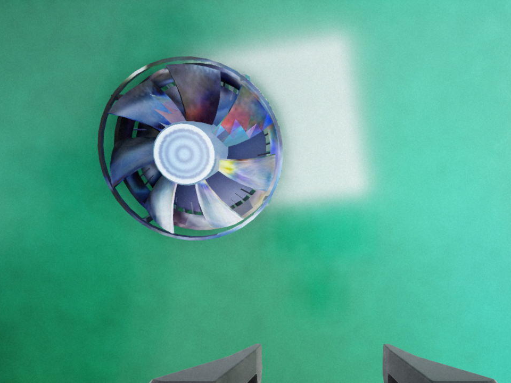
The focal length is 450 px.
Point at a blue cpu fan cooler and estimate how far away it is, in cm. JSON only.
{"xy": [197, 157], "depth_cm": 21.6}
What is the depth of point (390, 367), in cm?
17.6
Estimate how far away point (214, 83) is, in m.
0.230
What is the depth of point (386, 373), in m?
0.188
